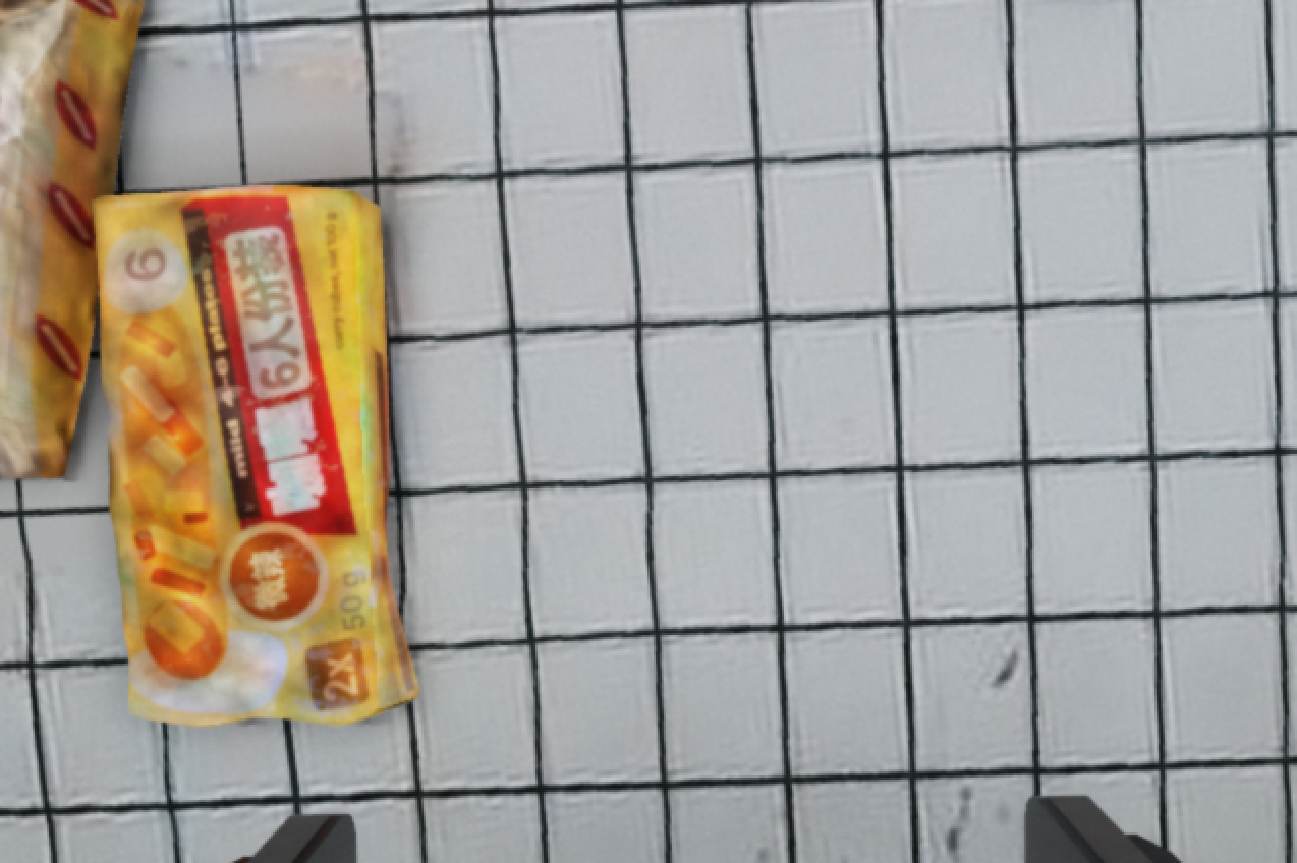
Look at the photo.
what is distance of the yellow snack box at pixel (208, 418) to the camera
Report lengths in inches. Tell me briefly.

The yellow snack box at pixel (208, 418) has a depth from the camera of 12.0 in.

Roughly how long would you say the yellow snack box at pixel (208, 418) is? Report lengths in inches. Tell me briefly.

Physically, the yellow snack box at pixel (208, 418) is about 6.1 in in length.

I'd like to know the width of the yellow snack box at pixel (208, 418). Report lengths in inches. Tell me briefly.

The yellow snack box at pixel (208, 418) has a width of 3.0 in.

